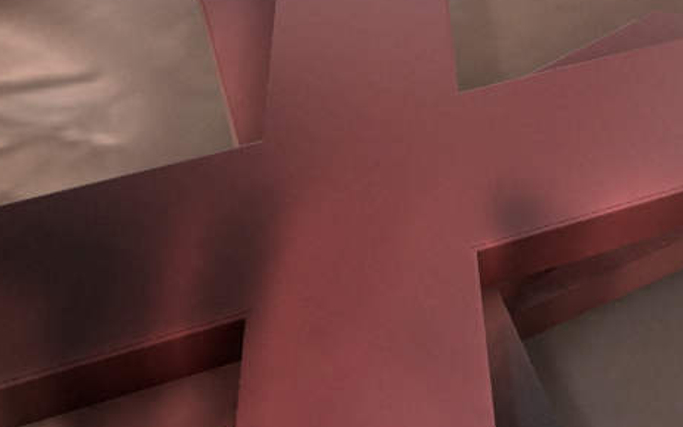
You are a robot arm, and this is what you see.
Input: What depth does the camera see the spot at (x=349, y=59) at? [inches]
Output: about 7.0 inches
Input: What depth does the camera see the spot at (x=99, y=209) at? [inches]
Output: about 6.1 inches
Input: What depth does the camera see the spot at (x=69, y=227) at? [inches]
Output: about 6.0 inches
